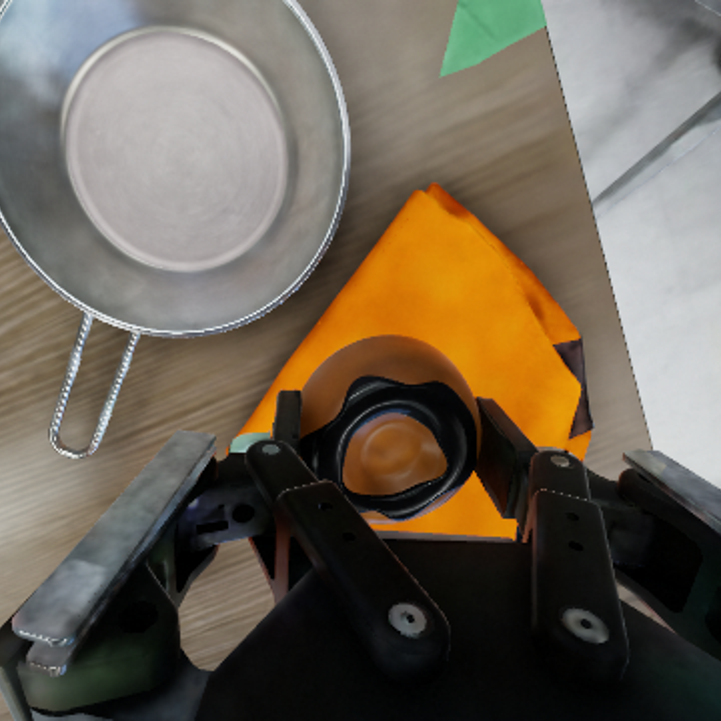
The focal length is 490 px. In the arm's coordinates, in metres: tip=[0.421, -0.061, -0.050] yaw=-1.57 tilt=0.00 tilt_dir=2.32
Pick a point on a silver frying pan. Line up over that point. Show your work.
Silver frying pan: pixel (151, 169)
Going straight down, the gripper lands at: (367, 370)
Gap right in the picture ≈ -0.094 m
Gap up in the picture ≈ 0.077 m
Picture right, in the arm's axes = (cos(yaw), sin(yaw)) = (cos(-1.57), sin(-1.57)) = (0.001, -1.000)
Picture up, in the arm's axes = (-sin(yaw), cos(yaw)) = (1.000, 0.001)
Move = gap right × picture right + gap up × picture up = -0.094 × (0.001, -1.000) + 0.077 × (1.000, 0.001) = (0.077, 0.094) m
Goal = tip + move = (0.421, -0.061) + (0.077, 0.094) = (0.498, 0.033) m
Distance to move = √(0.077² + 0.094²) = 0.122 m
Lined up before moving (within 0.02 m)? 0.122 ≥ 0.02, so no
